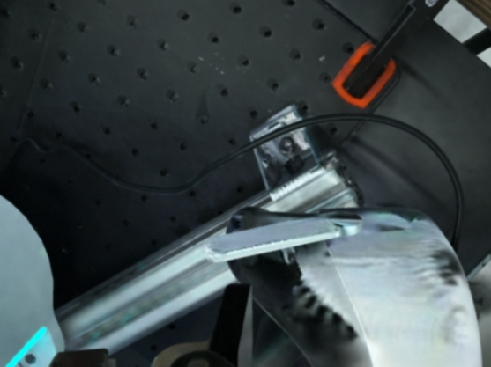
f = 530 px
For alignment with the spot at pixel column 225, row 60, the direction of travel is left.
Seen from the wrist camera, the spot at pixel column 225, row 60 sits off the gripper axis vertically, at 3 in up.
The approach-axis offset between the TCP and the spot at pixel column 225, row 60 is 8 in.
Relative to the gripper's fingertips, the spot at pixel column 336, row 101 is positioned 0 in left, 2 in up and 8 in forward.
